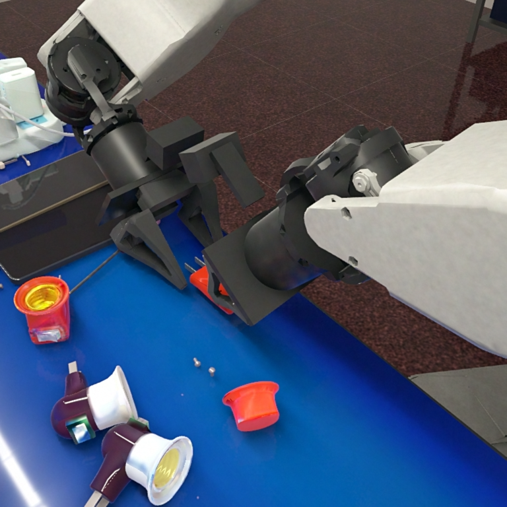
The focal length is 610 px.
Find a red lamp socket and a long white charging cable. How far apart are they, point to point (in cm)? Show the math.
Red lamp socket: at (30, 299), depth ≈ 51.0 cm
Long white charging cable: at (31, 123), depth ≈ 70.1 cm
Offset across the image ≈ 20.1 cm
Depth offset = 70.1 - 51.0 = 19.1 cm
Total distance = sqrt(offset across the image^2 + depth offset^2) = sqrt(20.1^2 + 19.1^2) = 27.7 cm
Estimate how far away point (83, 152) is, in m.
0.72
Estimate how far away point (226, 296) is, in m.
0.52
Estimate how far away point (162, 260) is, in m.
0.57
